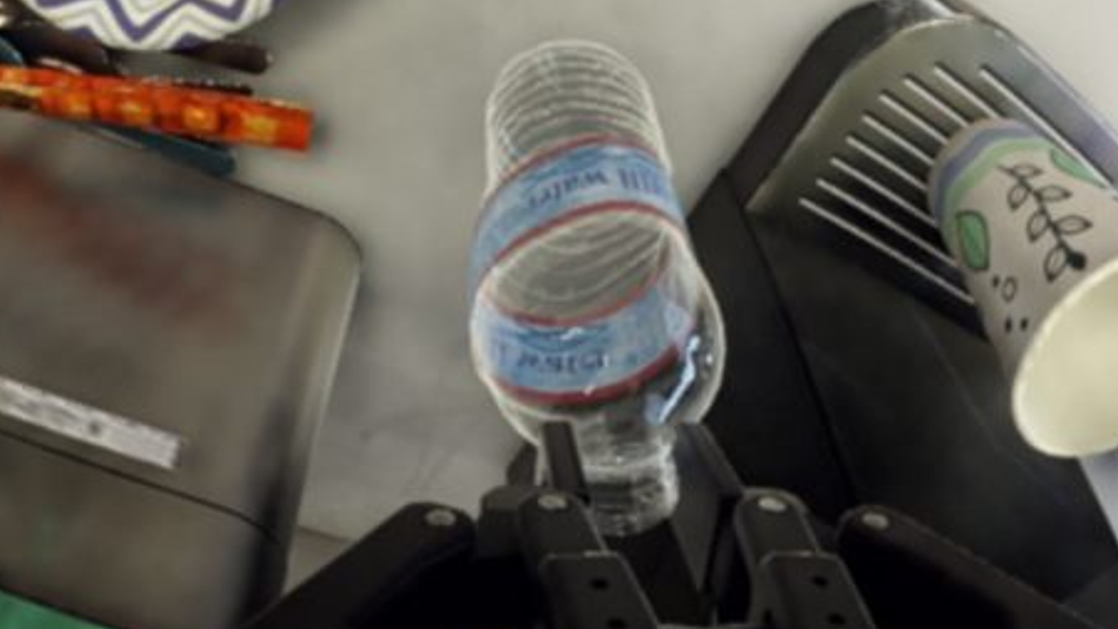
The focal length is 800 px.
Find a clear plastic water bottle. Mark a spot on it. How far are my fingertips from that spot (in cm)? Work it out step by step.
Where the fingertips would meet: pixel (618, 461), depth ≈ 17.5 cm
Clear plastic water bottle: pixel (583, 159), depth ≈ 20.9 cm
Ahead = object depth - fingertip depth = 20.9 - 17.5 = 3.4 cm
Right of the fingertips ≈ -0.2 cm
Down from the fingertips ≈ -7.8 cm
Total distance = sqrt(ahead^2 + right^2 + down^2) = sqrt(3.4^2 + (-0.2)^2 + (-7.8)^2) = 8.5 cm
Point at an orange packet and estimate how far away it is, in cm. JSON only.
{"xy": [80, 95], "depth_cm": 28.0}
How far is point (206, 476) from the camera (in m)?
0.237
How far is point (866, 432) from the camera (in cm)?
22.0
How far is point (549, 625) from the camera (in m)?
0.104
